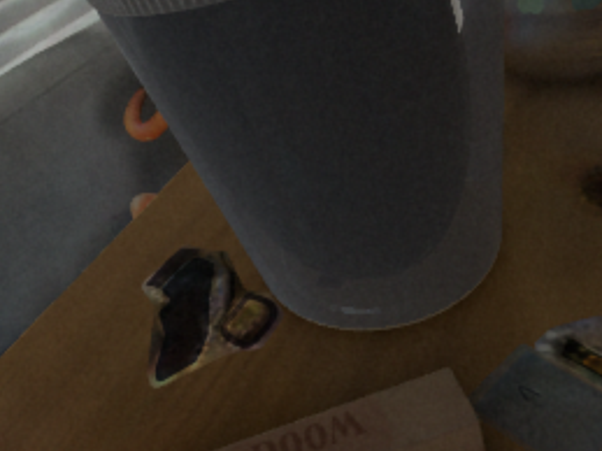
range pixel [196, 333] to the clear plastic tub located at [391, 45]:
13 centimetres
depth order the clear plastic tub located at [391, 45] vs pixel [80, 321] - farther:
pixel [80, 321]
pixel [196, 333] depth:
21 centimetres
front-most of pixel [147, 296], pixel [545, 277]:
pixel [545, 277]
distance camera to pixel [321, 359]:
19 centimetres
